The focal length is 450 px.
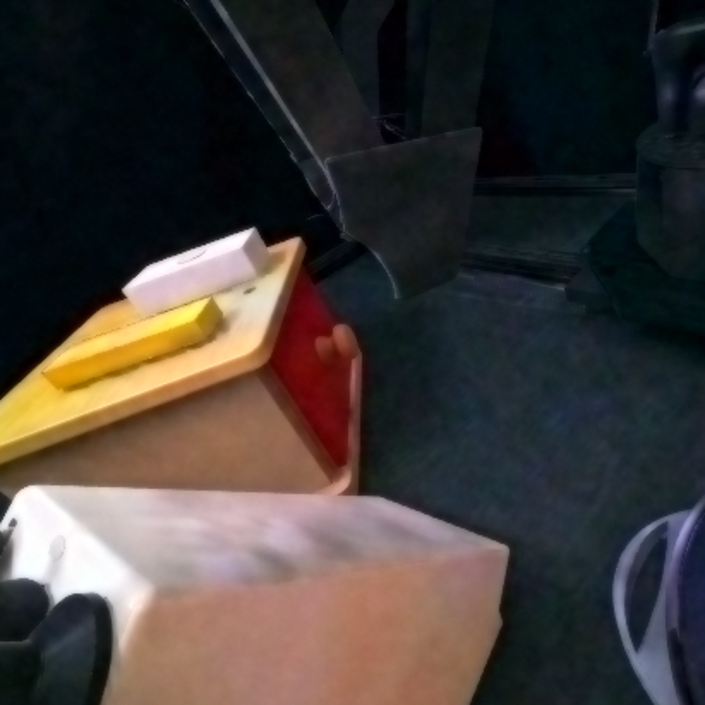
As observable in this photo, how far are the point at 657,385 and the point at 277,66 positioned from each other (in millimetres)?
254

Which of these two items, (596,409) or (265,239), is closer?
(596,409)

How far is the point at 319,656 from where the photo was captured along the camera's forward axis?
12.0 centimetres

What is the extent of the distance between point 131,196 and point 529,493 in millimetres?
435

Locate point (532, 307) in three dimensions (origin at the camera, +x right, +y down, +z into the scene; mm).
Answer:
(148, -39, 331)

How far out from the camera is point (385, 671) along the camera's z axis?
5.38 inches

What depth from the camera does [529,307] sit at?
0.333 metres

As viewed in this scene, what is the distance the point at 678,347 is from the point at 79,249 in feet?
1.607

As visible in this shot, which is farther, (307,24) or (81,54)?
(81,54)

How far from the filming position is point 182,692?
0.328 ft

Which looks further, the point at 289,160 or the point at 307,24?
the point at 289,160

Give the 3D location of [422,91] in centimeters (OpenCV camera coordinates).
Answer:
(1.1, -4.0, 6.2)

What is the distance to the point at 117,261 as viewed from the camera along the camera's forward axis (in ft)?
1.582

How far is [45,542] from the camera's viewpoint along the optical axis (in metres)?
0.123

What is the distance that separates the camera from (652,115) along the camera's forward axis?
382 millimetres

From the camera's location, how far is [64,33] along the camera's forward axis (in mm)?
412

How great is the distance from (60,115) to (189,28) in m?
0.139
